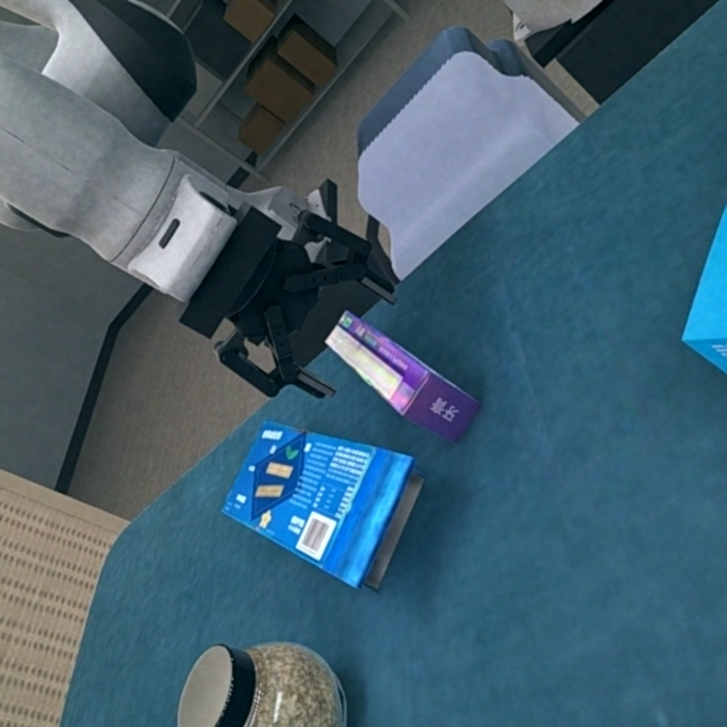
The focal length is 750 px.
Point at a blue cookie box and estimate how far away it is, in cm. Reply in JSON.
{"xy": [348, 514], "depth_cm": 54.7}
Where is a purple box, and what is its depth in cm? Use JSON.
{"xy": [362, 340], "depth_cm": 66.1}
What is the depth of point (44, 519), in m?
1.41
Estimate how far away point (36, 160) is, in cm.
46.3
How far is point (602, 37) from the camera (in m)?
0.73
